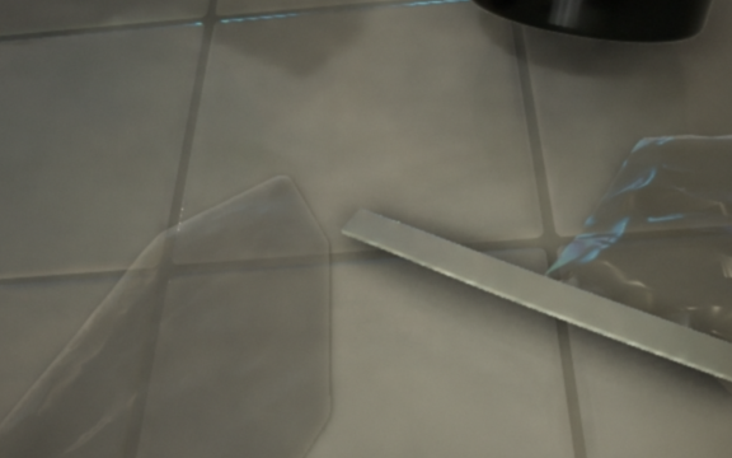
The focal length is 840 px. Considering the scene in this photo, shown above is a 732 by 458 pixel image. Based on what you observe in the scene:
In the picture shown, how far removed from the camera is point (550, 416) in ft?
0.672

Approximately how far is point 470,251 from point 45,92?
17.1 centimetres

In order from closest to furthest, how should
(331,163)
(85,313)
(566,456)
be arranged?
(566,456) → (85,313) → (331,163)

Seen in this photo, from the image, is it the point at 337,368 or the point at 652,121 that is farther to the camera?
the point at 652,121

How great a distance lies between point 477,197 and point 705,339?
0.078 m

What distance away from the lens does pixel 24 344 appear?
0.785 ft

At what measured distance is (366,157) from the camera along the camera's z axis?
26.4 cm

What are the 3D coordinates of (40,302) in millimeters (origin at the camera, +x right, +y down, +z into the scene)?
(-93, 21, 247)

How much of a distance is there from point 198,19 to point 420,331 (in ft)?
0.522

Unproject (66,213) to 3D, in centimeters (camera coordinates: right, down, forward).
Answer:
(-9.3, -0.5, 26.7)

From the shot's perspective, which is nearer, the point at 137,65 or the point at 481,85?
the point at 481,85

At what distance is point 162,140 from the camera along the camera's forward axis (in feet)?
0.919

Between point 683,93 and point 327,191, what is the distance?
11.6cm

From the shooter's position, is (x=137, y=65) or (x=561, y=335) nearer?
(x=561, y=335)

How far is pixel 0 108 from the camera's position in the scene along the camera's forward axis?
0.300 meters

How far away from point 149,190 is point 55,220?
0.030 meters

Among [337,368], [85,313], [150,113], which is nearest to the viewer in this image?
[337,368]

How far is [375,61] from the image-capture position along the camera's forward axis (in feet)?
0.950

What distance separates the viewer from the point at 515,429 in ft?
0.670

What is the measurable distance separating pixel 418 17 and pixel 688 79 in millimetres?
95

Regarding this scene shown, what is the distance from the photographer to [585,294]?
20.7cm

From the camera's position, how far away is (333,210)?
0.253 meters

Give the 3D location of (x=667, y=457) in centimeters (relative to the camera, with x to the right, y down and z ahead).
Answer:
(7.1, 5.4, 19.5)
